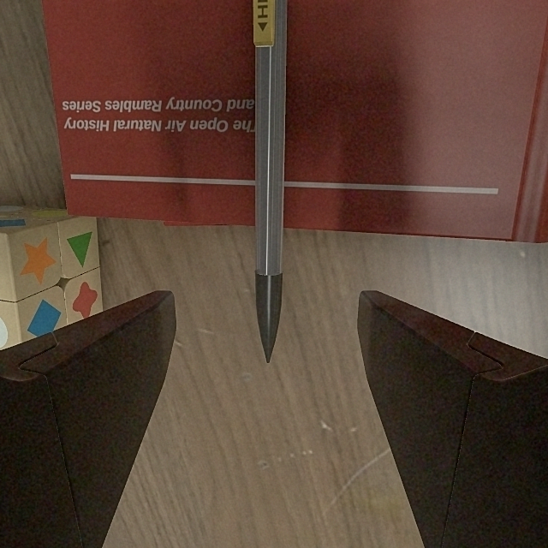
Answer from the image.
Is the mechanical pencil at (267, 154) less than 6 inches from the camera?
Yes
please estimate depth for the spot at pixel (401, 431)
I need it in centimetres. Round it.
8 centimetres
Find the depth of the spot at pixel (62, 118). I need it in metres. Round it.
0.14 metres
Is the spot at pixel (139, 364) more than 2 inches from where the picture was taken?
Yes
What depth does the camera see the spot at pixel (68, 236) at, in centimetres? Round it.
18 centimetres
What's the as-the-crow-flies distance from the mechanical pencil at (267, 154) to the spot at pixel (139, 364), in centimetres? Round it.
7 centimetres
